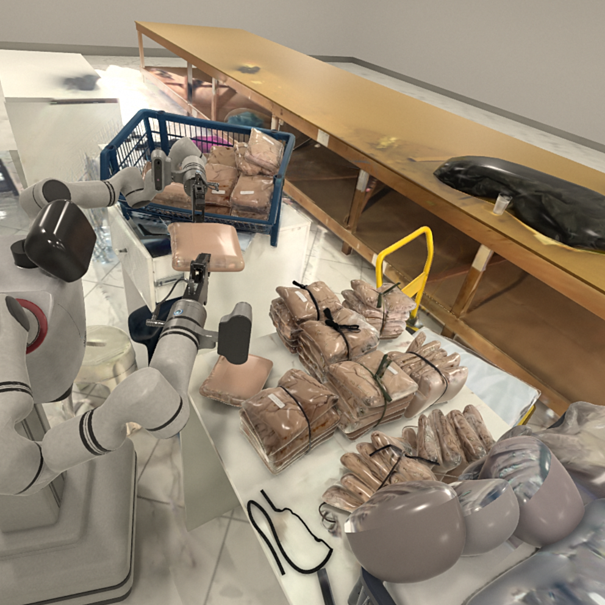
nearer the camera, the spot at pixel (449, 446) or the spot at pixel (162, 196) = The spot at pixel (449, 446).
nearer the camera, the spot at pixel (237, 159) or the spot at pixel (65, 347) = The spot at pixel (65, 347).
nearer the camera, the spot at pixel (280, 571) or the spot at pixel (91, 549) = The spot at pixel (280, 571).
nearer the camera, the blue crate at (109, 152) or the spot at pixel (421, 500) = The spot at pixel (421, 500).
distance between the blue crate at (109, 152) and the spot at pixel (162, 196) = 20 cm.
